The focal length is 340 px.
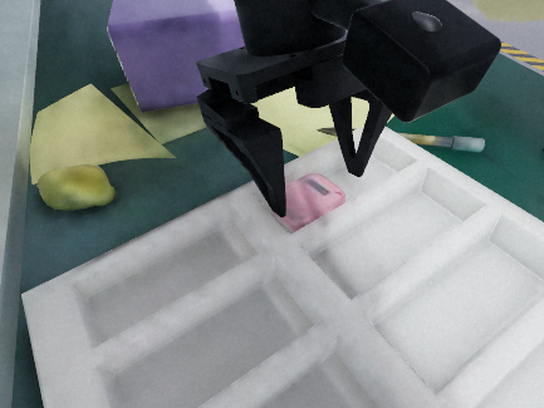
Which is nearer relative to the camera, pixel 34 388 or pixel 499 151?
pixel 34 388

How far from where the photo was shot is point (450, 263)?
0.21 meters

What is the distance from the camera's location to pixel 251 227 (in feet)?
0.76

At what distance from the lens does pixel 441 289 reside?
207mm

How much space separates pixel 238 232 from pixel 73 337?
0.388ft

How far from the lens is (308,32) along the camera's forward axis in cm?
17.7

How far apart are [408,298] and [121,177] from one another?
261 millimetres

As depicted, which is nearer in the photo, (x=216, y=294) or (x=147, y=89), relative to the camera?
(x=216, y=294)

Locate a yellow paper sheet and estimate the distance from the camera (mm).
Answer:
(182, 121), 378 mm

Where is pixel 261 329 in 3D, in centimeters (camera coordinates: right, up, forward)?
(-0.5, -7.6, 20.0)

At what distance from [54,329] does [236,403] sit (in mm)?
113

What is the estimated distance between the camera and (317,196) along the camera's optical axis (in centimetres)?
25.3

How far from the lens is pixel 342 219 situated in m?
0.23

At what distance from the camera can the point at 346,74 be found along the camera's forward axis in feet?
0.63

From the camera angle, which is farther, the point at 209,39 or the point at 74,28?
the point at 74,28

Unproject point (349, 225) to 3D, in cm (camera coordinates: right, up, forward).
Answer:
(5.7, -1.7, 24.0)

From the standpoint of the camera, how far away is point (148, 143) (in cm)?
35.5

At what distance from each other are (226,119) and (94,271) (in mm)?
127
